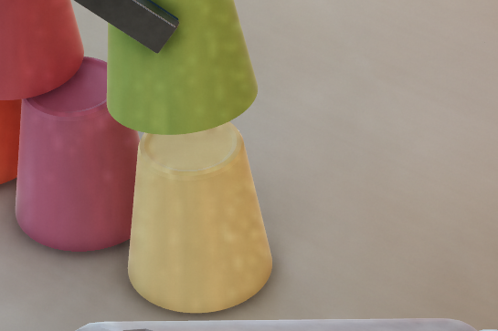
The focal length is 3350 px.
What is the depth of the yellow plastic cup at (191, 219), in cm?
172.7
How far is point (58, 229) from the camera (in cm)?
177.1
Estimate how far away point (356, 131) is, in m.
1.84
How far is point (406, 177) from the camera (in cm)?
180.3
